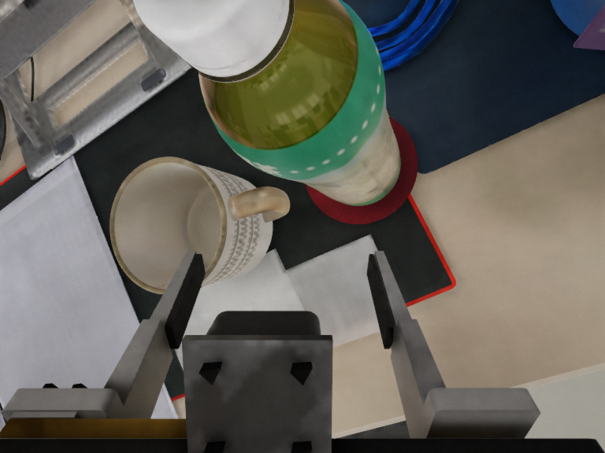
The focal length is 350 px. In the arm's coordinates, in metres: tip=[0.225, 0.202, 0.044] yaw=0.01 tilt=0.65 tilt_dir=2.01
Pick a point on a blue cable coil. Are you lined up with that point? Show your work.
Blue cable coil: pixel (402, 56)
Where the gripper would land if lowered straight down: (334, 250)
Error right in the image ≈ 0.050 m
Error up in the image ≈ 0.141 m
Image right, in the arm's axes = (cos(yaw), sin(yaw)) = (cos(0.01), sin(0.01)) = (1.000, 0.010)
Image up, in the arm's axes = (-sin(yaw), cos(yaw)) = (-0.010, 1.000)
Move = error right × image right + error up × image up = 0.050 × (1.000, 0.010) + 0.141 × (-0.010, 1.000) = (0.049, 0.141) m
Goal = tip + move = (0.225, 0.202) + (0.049, 0.141) = (0.274, 0.343) m
Length of the move = √(0.049² + 0.141²) = 0.149 m
Lined up (within 0.02 m)? 0.149 ≥ 0.02, so no
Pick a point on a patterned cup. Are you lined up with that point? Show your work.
Patterned cup: pixel (227, 222)
Where the gripper would land if lowered straight down: (334, 250)
Error right in the image ≈ -0.048 m
Error up in the image ≈ 0.020 m
Image right, in the arm's axes = (cos(yaw), sin(yaw)) = (cos(0.01), sin(0.01)) = (1.000, 0.010)
Image up, in the arm's axes = (-sin(yaw), cos(yaw)) = (-0.010, 1.000)
Move = error right × image right + error up × image up = -0.048 × (1.000, 0.010) + 0.020 × (-0.010, 1.000) = (-0.048, 0.020) m
Goal = tip + move = (0.225, 0.202) + (-0.048, 0.020) = (0.177, 0.222) m
Length of the move = √((-0.048)² + 0.020²) = 0.052 m
Lined up (within 0.02 m)? 0.052 ≥ 0.02, so no
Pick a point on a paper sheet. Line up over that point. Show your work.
Paper sheet: pixel (53, 178)
Where the gripper would land if lowered straight down: (334, 250)
Error right in the image ≈ -0.291 m
Error up in the image ≈ 0.068 m
Image right, in the arm's axes = (cos(yaw), sin(yaw)) = (cos(0.01), sin(0.01)) = (1.000, 0.010)
Image up, in the arm's axes = (-sin(yaw), cos(yaw)) = (-0.010, 1.000)
Move = error right × image right + error up × image up = -0.291 × (1.000, 0.010) + 0.068 × (-0.010, 1.000) = (-0.292, 0.065) m
Goal = tip + move = (0.225, 0.202) + (-0.292, 0.065) = (-0.067, 0.267) m
Length of the move = √((-0.292)² + 0.065²) = 0.299 m
Lined up before the move (within 0.02 m)? 0.299 ≥ 0.02, so no
